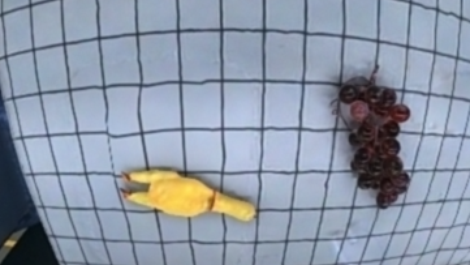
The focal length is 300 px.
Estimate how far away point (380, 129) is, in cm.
25.2
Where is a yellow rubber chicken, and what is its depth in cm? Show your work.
Pixel: (165, 197)
Opposite edges: (122, 176), (250, 219)
Span in pixels = √((250 - 122)² + (219 - 176)²) = 135 px
Physical span ≈ 13.9 cm
Depth = focal length · physical span / span in pixels = 300 · 13.9 / 135 = 30.9 cm
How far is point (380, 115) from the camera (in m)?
0.242
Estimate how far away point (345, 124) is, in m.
0.273
